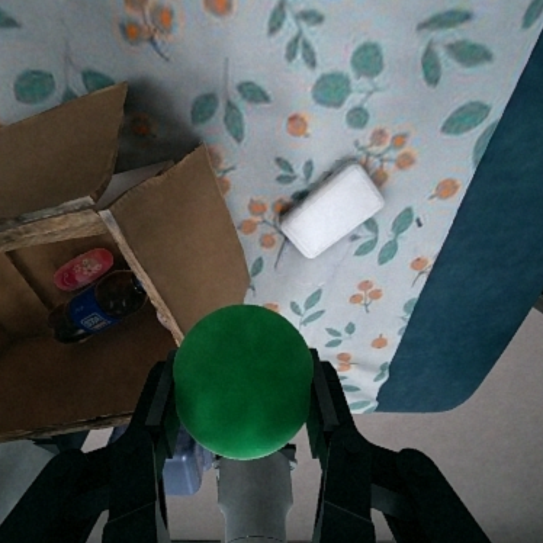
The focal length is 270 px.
In the real world, how wide is the white rounded block seen at (x=340, y=202), in centimeters? Just the number. Answer: 6.6
Would the bottle seen at (x=76, y=317) make it through a 2 cm-wide passage? Write 1 for yes and 0 for no. Answer: 0
Can you estimate how far the white rounded block seen at (x=340, y=202) is from the bottle seen at (x=76, y=317), in centimeters? Just the number. Answer: 33.7
What's the grasp width for the green ball seen at (x=225, y=372), in centimeters? Just the number. Answer: 5.2
